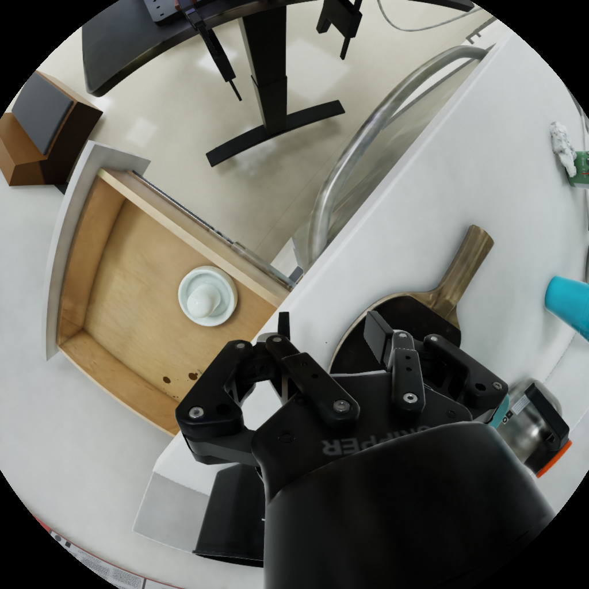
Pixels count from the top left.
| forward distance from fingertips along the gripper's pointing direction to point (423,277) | 5 centimeters. |
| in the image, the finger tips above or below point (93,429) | Above. |
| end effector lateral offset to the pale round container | Left: 14 centimeters. |
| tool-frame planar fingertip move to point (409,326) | Right: 9 centimeters, then down: 3 centimeters. |
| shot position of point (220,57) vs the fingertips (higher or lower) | Higher. |
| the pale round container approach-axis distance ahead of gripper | 18 centimeters. |
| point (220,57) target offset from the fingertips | Left: 11 centimeters, then up: 30 centimeters, then forward: 11 centimeters. |
